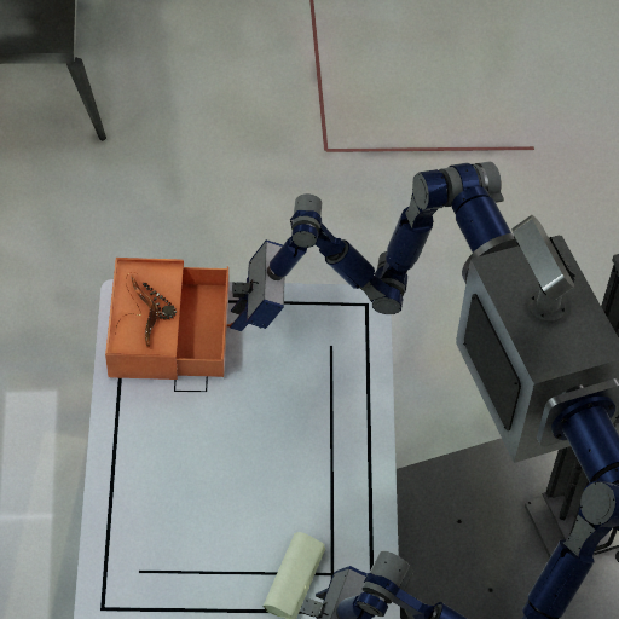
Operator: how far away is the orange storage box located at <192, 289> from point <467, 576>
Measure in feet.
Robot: 2.8ft
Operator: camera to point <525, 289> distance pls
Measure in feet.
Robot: 9.6ft
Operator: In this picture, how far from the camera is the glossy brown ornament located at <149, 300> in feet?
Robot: 11.1ft
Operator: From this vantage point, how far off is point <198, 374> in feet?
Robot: 11.1ft
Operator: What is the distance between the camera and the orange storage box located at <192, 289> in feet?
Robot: 11.5ft
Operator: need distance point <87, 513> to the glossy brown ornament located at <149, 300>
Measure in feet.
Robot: 1.5ft
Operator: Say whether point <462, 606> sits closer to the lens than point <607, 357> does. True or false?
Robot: False
